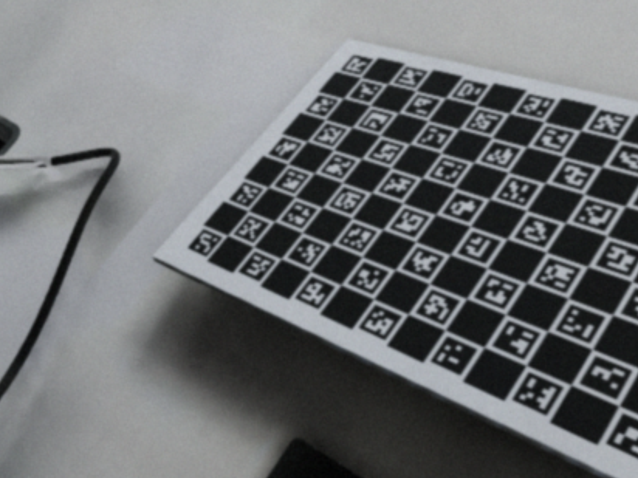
Question: From this vantage point, how far off is the checkerboard calibration board at (542, 328)? I need it in millimeters. Format: JSON
Answer: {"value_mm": 409}

Question: Depth of pixel (212, 56) from the viewer? I need it in millimeters. Format: JSON
Answer: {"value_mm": 630}

Question: What's the distance to pixel (421, 472) from the camera position? I need it in millimeters. Format: JSON
Answer: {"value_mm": 419}

Question: how far apart the checkerboard calibration board at (542, 328) and pixel (421, 472)
I need it in millimeters. Format: JSON
Answer: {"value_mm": 87}

Question: For this image, is the camera closer to pixel (217, 376) or not, when compared with pixel (606, 344)? Format: JSON
Answer: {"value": false}

